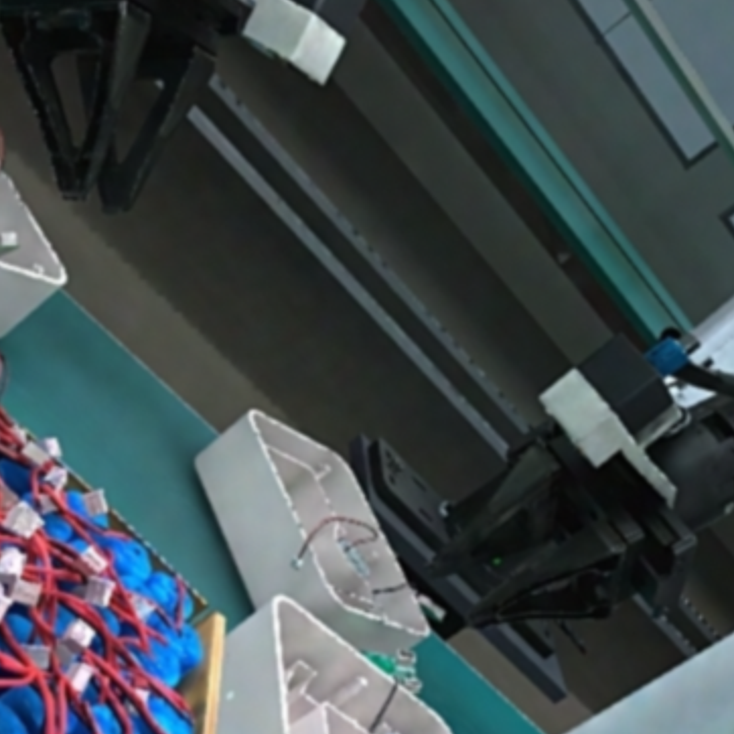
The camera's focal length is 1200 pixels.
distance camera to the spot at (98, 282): 244.2 cm
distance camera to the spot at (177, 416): 65.1 cm
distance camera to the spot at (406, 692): 53.3 cm
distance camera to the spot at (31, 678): 27.6 cm
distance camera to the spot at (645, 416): 50.2 cm
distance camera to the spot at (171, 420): 64.1 cm
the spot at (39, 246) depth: 53.8 cm
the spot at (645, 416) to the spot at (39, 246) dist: 27.1 cm
